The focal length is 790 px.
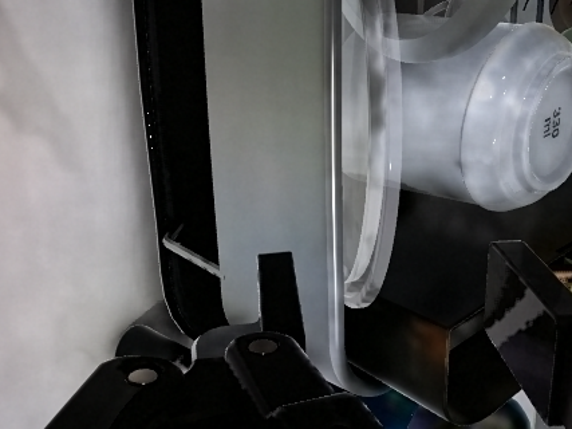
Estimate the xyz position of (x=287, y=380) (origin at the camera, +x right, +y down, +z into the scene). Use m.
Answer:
(0.000, 0.023, 0.113)

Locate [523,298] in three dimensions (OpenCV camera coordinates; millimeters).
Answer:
(44, 16, 149)

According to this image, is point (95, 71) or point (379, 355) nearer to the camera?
point (379, 355)

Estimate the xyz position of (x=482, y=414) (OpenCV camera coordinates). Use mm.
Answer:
(78, 79, 317)

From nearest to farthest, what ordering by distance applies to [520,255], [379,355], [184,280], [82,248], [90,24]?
[520,255] → [379,355] → [90,24] → [82,248] → [184,280]

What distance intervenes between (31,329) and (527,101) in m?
0.227

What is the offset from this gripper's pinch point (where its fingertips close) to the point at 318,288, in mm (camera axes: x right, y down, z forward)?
(-10, 12, 116)

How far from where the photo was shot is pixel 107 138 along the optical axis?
0.351 m

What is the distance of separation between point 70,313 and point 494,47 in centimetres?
21.5

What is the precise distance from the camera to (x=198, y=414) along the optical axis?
11.5 centimetres

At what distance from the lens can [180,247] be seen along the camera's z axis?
0.348 metres

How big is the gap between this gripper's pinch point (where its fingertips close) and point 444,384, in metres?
0.125

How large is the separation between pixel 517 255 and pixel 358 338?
0.529 ft

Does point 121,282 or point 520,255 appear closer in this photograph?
point 520,255

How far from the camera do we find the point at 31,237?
0.334 m

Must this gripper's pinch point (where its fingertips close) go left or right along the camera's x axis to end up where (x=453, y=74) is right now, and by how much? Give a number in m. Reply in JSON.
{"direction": "right", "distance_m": 0.045}

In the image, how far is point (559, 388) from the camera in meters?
0.137

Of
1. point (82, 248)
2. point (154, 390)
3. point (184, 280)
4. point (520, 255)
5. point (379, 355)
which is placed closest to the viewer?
point (154, 390)

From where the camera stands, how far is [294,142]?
0.902 feet

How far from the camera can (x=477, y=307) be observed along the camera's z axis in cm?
29.0

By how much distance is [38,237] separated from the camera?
0.337 meters

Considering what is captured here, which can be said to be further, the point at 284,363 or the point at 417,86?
the point at 417,86

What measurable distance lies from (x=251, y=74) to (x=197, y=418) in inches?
7.25

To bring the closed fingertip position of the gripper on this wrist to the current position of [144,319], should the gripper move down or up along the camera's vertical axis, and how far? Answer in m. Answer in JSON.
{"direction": "down", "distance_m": 0.037}

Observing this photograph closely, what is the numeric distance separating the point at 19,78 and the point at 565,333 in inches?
9.79

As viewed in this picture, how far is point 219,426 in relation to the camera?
0.116m

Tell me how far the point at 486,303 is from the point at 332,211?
107 millimetres
